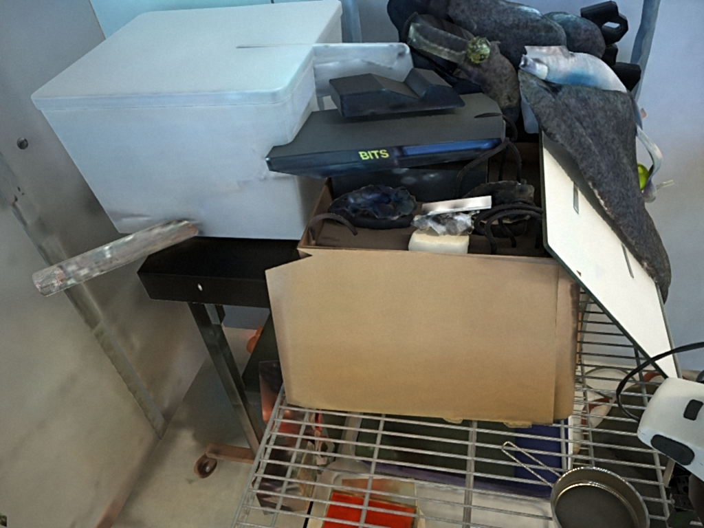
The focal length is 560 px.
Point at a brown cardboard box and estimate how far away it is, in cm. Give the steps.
Position in the image: (382, 348)
Edges: (268, 287), (578, 319)
Size in the image = √((578 − 268)² + (319 − 287)²) = 312 px
Real size ≈ 37.9 cm
Distance = focal length × real size ÷ size in the image = 560 × 37.9 ÷ 312 = 68.0 cm
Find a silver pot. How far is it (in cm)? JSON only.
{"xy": [603, 493], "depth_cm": 63.0}
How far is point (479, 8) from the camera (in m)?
0.812
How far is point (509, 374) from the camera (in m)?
0.685
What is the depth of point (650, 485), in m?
1.234
